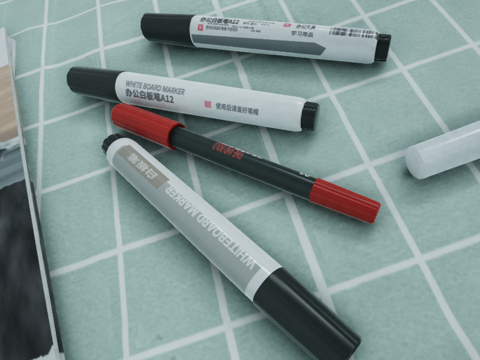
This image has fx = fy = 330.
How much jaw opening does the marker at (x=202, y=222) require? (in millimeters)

16

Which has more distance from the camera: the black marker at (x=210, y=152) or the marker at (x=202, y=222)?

black marker

